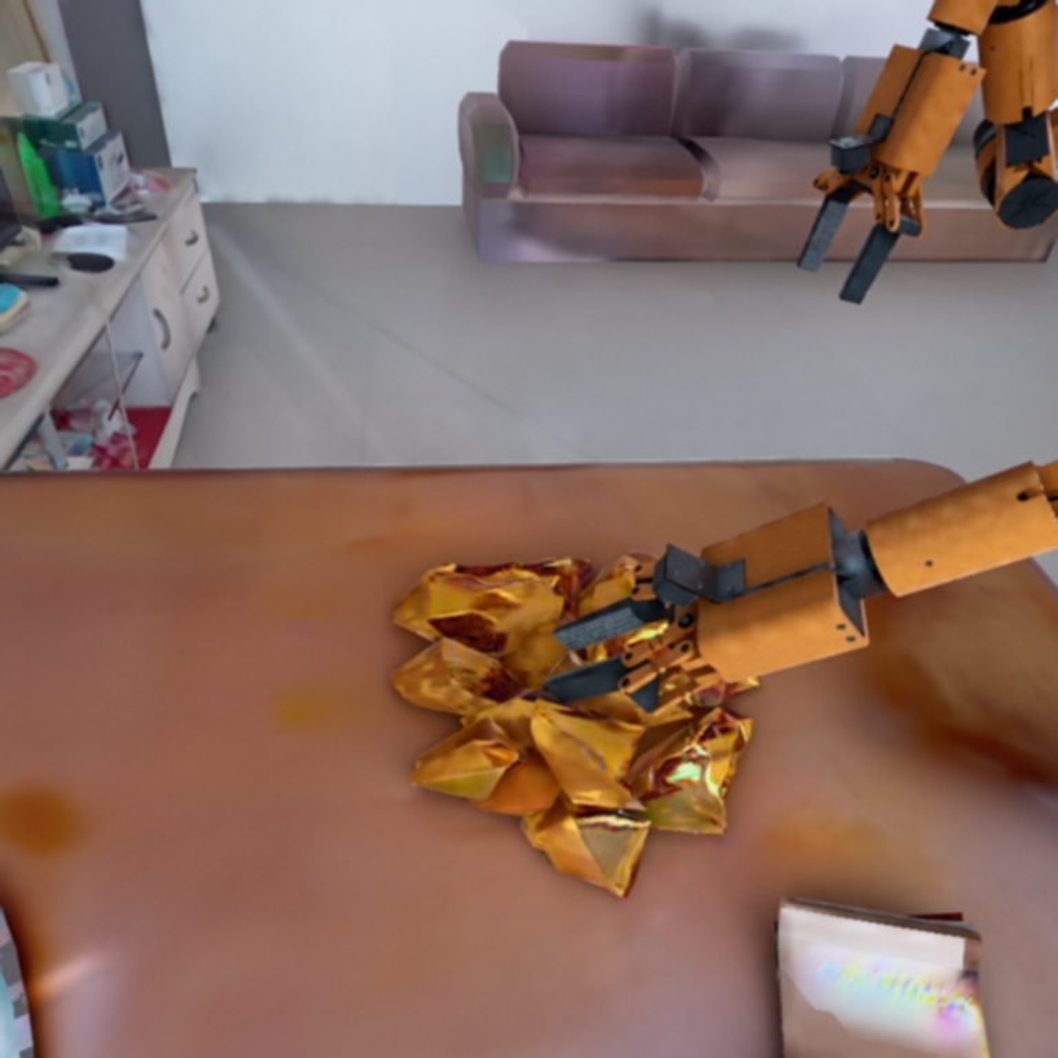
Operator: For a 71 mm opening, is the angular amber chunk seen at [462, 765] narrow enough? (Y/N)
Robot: Y.
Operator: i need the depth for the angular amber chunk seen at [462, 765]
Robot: 507 mm.
